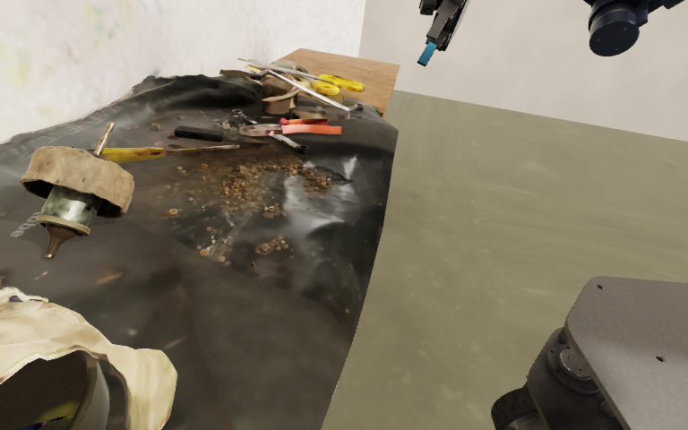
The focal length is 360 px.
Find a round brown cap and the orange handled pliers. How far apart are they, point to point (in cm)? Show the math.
Round brown cap: pixel (90, 175), depth ≈ 32.5 cm
Orange handled pliers: pixel (279, 129), depth ≈ 62.0 cm
Gap in the image plane ≈ 16.3 cm
Depth gap = 62.0 - 32.5 = 29.5 cm
Total distance = √(gap in the image plane² + depth gap²) = √(16.3² + 29.5²) = 33.7 cm
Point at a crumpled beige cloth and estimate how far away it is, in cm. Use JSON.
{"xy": [36, 320], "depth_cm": 18.8}
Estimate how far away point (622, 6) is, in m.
0.65
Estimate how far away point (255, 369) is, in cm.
26.8
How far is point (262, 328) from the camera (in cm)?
29.8
